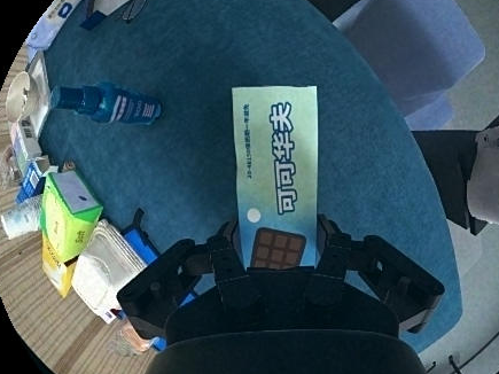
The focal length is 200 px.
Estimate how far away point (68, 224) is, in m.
0.19
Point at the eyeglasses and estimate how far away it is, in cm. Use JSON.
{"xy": [135, 12], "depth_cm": 17.2}
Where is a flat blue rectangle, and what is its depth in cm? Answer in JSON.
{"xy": [141, 242], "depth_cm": 26.4}
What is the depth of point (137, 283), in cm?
6.7
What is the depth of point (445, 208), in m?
0.32
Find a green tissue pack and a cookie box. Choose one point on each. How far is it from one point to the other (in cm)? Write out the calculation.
Green tissue pack: pixel (59, 223), depth ≈ 18.9 cm
Cookie box: pixel (286, 124), depth ≈ 12.1 cm
Gap in the image plane ≈ 36.8 cm
Depth gap = 18.9 − 12.1 = 6.8 cm
Total distance = √(gap in the image plane² + depth gap²) = √(36.8² + 6.8²) = 37.4 cm
